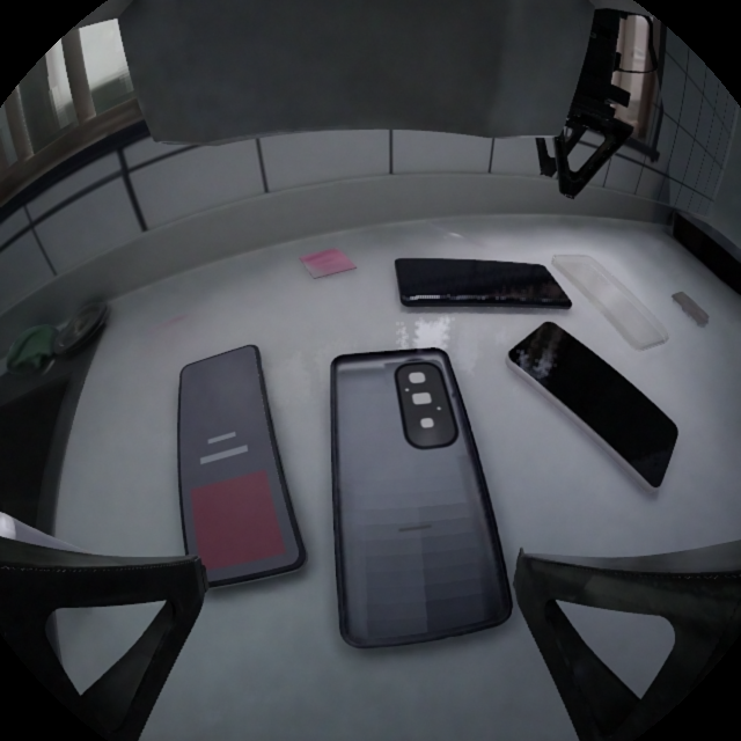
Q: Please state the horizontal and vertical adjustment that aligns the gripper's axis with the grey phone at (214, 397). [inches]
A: Left 3.8 in, up 2.1 in
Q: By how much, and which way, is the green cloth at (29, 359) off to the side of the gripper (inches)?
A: Left 15.7 in
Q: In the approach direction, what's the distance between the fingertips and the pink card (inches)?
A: 8.0 in
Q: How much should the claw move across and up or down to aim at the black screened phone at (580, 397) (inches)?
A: Right 5.6 in, up 2.0 in
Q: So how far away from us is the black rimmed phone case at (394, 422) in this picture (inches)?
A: 7.0 in
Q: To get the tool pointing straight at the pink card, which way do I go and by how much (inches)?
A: Left 1.8 in, up 6.9 in
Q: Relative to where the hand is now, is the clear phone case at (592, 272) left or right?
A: Right
